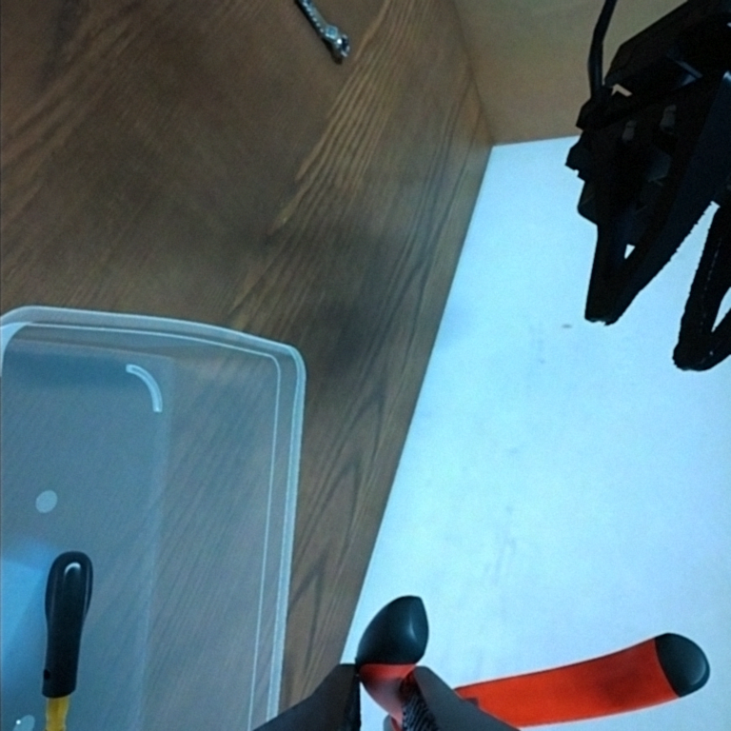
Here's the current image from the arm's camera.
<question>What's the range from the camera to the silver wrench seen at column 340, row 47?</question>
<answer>52.0 cm</answer>
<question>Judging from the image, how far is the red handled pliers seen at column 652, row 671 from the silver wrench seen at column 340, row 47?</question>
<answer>52.8 cm</answer>
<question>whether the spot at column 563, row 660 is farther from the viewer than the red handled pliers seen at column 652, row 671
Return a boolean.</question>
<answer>True</answer>
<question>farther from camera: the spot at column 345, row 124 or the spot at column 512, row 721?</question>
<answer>The spot at column 345, row 124</answer>
